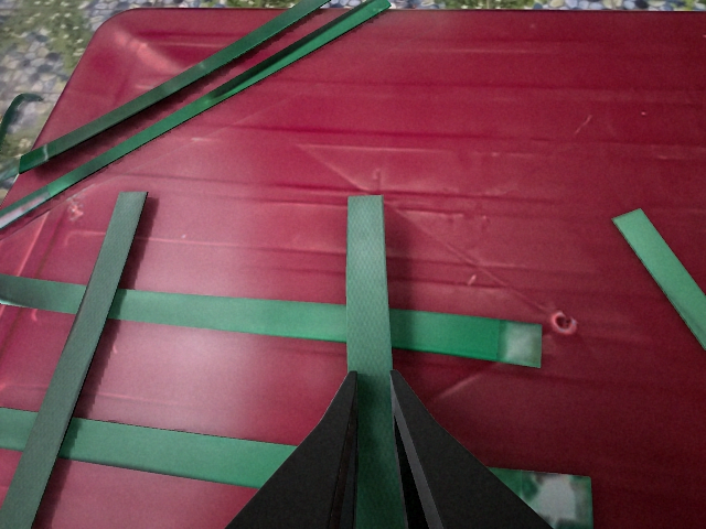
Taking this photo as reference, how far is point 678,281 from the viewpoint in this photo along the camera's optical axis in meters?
0.12

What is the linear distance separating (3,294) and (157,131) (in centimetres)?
11.7

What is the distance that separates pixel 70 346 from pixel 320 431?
0.14m

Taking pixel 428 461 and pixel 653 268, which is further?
pixel 653 268

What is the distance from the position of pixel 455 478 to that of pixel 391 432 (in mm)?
51

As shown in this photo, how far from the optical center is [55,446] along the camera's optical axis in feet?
0.36

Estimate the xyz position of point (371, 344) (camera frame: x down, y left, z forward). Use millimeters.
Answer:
(31, -7, 101)

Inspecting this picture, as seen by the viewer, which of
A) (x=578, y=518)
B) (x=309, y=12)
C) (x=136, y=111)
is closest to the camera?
(x=578, y=518)

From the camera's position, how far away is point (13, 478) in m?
0.11

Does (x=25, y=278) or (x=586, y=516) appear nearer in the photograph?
(x=586, y=516)

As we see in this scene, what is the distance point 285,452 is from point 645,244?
0.635 feet

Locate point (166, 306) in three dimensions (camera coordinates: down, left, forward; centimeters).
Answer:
(2.1, 9.2, 12.9)

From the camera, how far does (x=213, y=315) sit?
0.13m

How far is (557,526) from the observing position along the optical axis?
0.323 feet

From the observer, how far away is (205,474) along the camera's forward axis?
109 mm

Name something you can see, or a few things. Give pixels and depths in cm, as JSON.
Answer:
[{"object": "green strip", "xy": [118, 249], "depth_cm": 13.6}]

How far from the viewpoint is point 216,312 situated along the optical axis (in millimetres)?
128

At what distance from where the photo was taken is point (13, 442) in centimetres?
11.5
